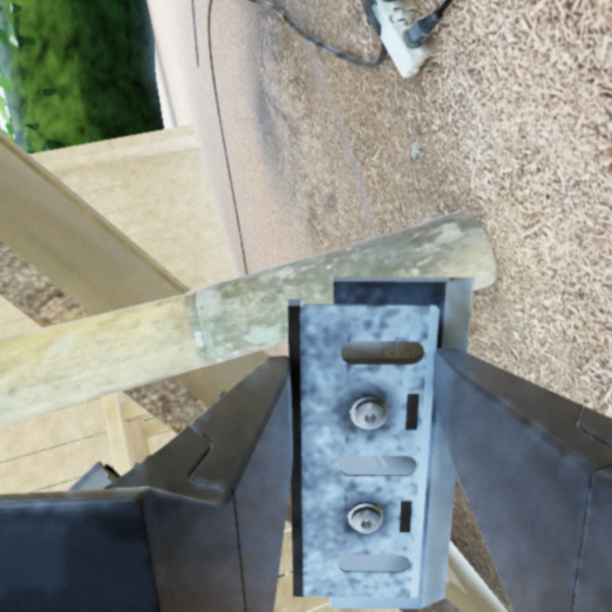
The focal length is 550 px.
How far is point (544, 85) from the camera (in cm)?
41.7
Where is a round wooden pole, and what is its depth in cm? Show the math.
Position in the image: (172, 341)
Endpoints: (83, 318), (105, 396)
Apparent size = √((105 - 83)² + (396 - 318)²) = 81 px
Physical size ≈ 7.2 cm
Depth = focal length · physical size / apparent size = 550 · 7.2 / 81 = 48.9 cm
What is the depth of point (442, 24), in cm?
51.1
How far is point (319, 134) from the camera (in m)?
1.002
